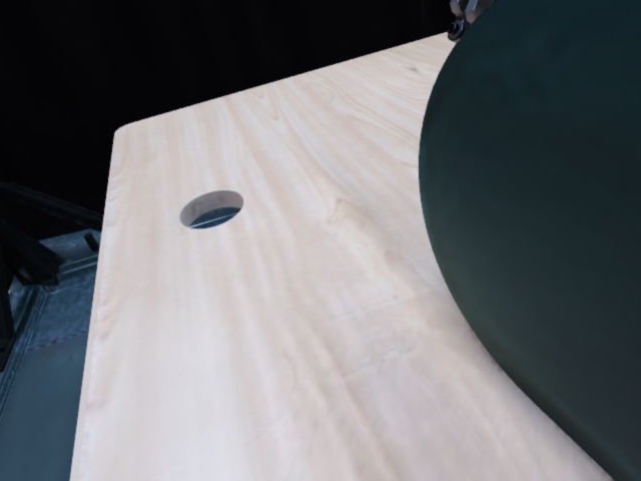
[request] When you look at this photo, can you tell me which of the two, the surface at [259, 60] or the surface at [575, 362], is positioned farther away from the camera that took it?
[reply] The surface at [259, 60].
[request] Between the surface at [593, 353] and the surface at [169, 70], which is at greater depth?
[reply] The surface at [169, 70].
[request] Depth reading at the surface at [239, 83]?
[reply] 143.2 cm.
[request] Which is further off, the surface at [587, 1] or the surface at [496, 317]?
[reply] The surface at [496, 317].
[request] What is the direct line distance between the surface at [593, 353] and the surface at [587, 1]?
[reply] 9.9 cm.
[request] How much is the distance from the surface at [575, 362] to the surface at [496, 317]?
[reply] 3.3 cm.
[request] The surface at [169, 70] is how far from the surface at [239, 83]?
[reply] 23.2 cm.
